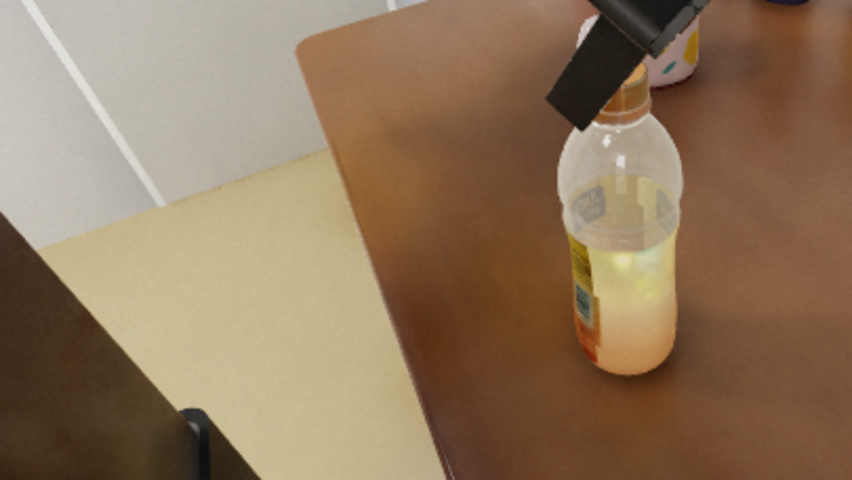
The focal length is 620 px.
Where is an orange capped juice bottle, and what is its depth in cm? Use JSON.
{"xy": [619, 304], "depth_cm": 36.3}
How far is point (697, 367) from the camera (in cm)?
41.0
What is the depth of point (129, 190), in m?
1.884
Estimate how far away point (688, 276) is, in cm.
47.0
